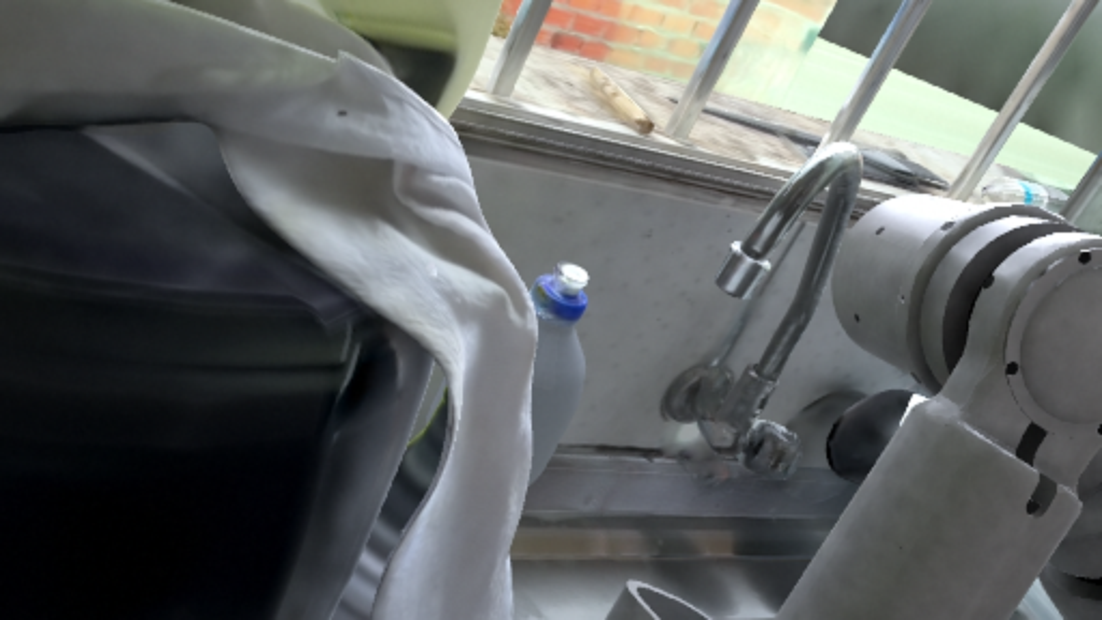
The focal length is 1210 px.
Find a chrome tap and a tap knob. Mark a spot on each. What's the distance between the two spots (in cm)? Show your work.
Chrome tap: at (728, 423), depth ≈ 76.7 cm
Tap knob: at (767, 448), depth ≈ 77.8 cm
Offset across the image ≈ 3.2 cm
Depth offset = 77.8 − 76.7 = 1.1 cm
Total distance = √(offset across the image² + depth offset²) = √(3.2² + 1.1²) = 3.4 cm
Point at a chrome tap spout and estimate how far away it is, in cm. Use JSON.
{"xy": [745, 270], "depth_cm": 58.8}
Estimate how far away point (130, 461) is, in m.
0.310
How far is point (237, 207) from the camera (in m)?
0.372
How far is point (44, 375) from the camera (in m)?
0.295
